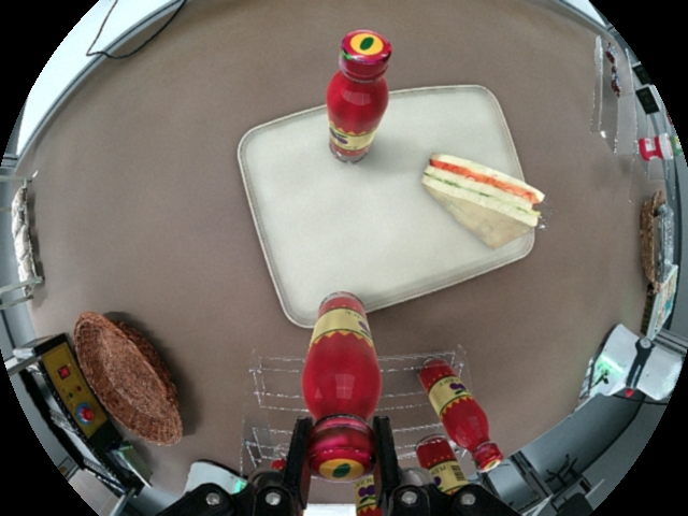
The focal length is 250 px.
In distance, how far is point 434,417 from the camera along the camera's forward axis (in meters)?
0.347

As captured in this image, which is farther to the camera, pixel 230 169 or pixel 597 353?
pixel 597 353

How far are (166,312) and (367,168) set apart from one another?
0.364m

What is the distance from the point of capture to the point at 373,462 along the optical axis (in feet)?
0.233

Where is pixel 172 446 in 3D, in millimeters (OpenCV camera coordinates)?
(-404, 444, 353)

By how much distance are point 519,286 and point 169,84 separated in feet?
2.153

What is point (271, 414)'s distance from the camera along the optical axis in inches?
13.20

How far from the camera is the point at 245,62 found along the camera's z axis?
26.0cm

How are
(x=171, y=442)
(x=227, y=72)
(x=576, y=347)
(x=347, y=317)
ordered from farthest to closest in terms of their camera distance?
1. (x=576, y=347)
2. (x=171, y=442)
3. (x=227, y=72)
4. (x=347, y=317)

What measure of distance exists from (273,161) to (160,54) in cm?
35.3

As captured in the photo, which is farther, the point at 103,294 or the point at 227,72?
the point at 103,294

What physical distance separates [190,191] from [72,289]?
1.373 ft

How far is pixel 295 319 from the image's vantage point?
299 millimetres

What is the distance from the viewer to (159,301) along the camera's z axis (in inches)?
11.97

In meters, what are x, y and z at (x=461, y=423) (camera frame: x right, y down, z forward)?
(0.121, 0.170, 0.192)

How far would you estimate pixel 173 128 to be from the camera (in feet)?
0.883

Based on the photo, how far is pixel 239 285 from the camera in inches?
11.98
